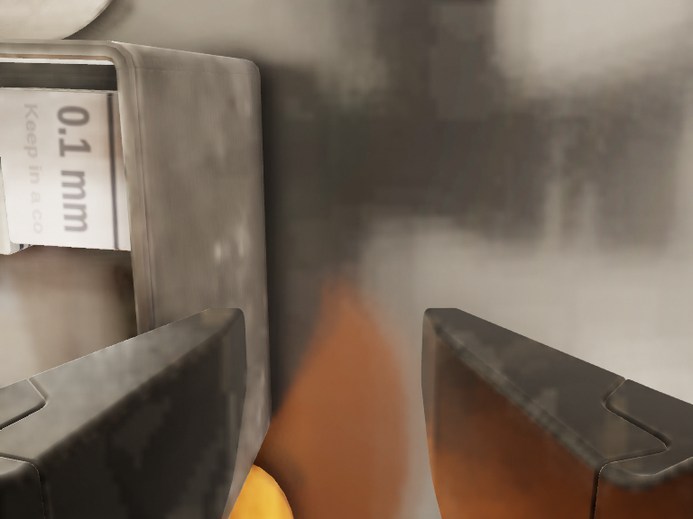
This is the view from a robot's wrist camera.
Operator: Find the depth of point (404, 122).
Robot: 0.154 metres.
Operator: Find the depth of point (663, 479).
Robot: 0.036 metres.
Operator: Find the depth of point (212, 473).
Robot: 0.076 metres.
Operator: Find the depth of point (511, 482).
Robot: 0.058 metres.
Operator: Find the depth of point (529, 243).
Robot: 0.157 metres.
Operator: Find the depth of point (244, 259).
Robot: 0.143 metres.
